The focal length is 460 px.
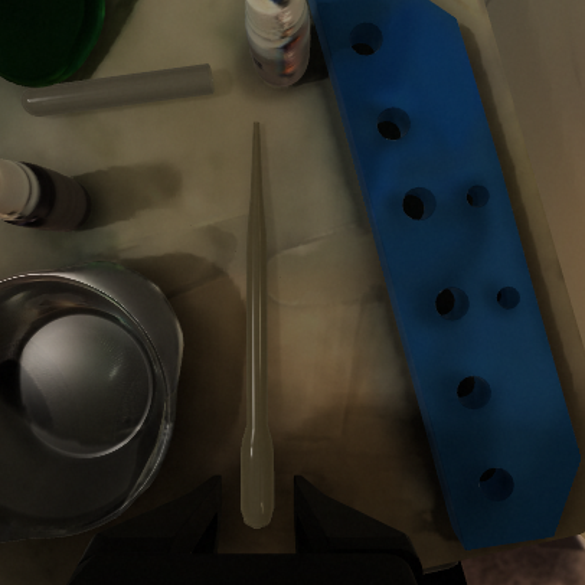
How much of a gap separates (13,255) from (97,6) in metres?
0.104

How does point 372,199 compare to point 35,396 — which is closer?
point 372,199

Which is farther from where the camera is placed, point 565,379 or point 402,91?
point 565,379

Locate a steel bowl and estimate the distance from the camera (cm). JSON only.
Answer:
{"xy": [95, 345], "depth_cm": 18.1}

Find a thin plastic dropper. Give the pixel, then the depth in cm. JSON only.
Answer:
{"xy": [257, 484], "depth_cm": 17.1}

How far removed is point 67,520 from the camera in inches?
6.29

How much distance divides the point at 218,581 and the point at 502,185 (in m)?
0.146

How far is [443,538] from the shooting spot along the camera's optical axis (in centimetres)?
18.5

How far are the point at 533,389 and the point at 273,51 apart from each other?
145 mm

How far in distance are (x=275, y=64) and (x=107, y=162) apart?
7.8 cm

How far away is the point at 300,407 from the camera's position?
183 mm

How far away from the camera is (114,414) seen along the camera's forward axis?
0.599ft

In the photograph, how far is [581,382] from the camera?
18.0 cm

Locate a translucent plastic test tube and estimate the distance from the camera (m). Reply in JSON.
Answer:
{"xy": [107, 98], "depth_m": 0.168}

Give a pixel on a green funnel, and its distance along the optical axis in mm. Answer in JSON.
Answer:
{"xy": [51, 16], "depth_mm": 172}

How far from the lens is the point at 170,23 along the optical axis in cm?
17.5

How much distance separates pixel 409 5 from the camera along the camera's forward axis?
15.9 cm

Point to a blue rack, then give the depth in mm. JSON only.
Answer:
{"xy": [506, 375], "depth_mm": 165}

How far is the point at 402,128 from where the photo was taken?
0.171 meters

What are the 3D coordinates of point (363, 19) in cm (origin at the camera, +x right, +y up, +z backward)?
(2.5, 9.7, -15.9)

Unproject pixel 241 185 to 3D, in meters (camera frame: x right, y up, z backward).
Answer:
(-0.021, 0.043, -0.178)

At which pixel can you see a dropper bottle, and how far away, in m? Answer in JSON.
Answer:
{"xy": [271, 54], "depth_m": 0.147}
